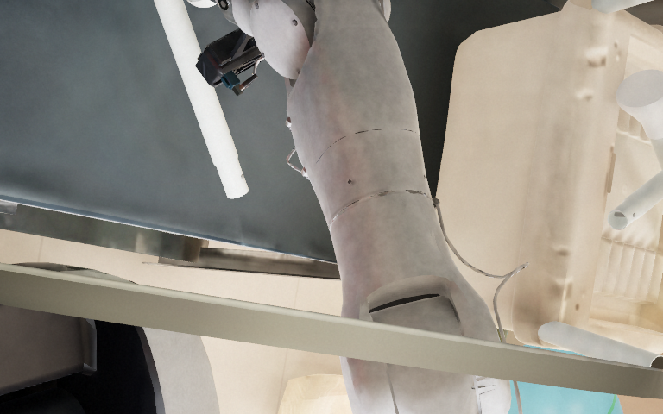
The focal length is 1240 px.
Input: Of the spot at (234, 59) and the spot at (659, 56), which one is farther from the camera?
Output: spot at (659, 56)
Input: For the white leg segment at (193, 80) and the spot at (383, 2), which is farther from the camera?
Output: white leg segment at (193, 80)
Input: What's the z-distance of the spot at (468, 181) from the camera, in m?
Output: 1.56
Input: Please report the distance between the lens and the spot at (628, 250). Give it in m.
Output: 1.59
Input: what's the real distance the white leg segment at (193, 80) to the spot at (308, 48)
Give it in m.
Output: 0.27
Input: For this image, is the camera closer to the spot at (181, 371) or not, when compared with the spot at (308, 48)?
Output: no
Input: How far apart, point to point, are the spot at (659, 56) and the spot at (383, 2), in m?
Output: 0.66
